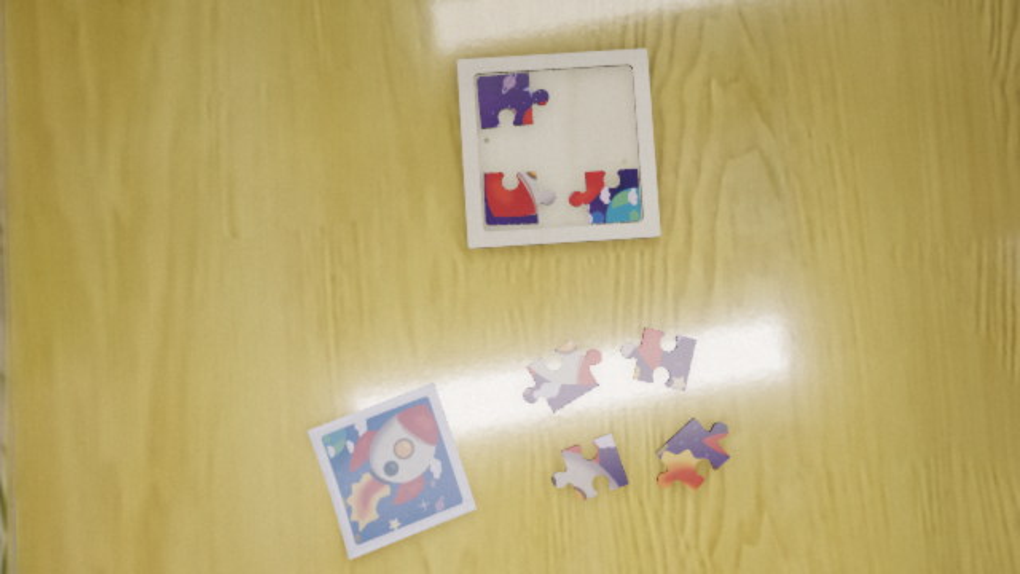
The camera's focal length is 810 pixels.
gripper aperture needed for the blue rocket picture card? about 75 mm
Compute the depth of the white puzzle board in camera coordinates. about 471 mm
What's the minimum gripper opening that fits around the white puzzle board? about 110 mm
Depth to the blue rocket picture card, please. about 459 mm
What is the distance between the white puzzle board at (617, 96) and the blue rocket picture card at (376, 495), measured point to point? about 266 mm
